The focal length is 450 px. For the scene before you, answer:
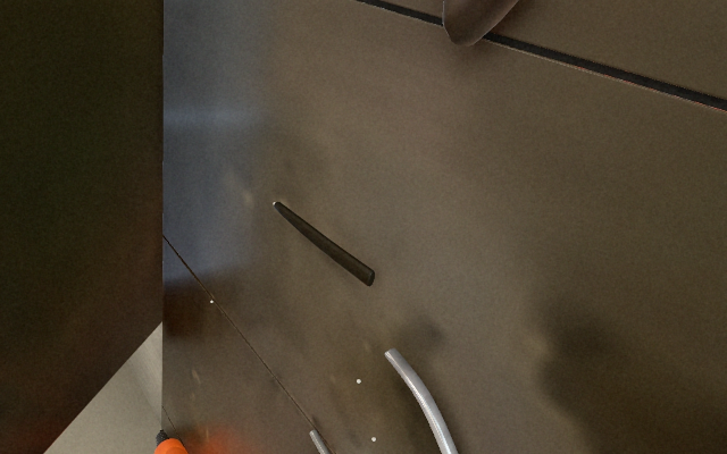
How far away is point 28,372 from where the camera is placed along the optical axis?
208 millimetres

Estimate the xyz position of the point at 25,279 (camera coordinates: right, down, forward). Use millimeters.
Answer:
(-139, 22, 187)

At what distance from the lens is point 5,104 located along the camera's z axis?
0.496 feet

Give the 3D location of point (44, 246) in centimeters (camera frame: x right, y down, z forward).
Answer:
(-13.5, 0.8, 19.1)

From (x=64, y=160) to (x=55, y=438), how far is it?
0.16 metres

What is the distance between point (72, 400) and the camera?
25.1 cm

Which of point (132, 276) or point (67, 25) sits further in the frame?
point (132, 276)

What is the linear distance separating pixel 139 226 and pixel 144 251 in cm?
2.2

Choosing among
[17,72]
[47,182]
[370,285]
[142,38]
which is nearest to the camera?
[370,285]

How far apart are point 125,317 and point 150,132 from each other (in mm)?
118

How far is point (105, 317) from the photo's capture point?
25.5 cm

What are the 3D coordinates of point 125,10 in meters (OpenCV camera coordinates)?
(-0.100, -0.091, 0.191)

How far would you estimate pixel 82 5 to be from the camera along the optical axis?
0.17 m

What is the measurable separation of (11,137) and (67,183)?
1.42 inches

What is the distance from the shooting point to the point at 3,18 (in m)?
0.14

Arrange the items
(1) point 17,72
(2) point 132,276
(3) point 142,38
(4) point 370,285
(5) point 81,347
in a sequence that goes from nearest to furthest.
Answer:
(4) point 370,285, (1) point 17,72, (3) point 142,38, (5) point 81,347, (2) point 132,276

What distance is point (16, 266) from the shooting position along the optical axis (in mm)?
179

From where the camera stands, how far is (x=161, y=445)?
0.29 meters

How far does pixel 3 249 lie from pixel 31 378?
77 mm

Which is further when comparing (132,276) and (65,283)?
(132,276)

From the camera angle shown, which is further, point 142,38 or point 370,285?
point 142,38

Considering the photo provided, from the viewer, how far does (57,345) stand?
0.22 m

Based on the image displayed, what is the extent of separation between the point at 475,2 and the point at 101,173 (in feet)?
0.64
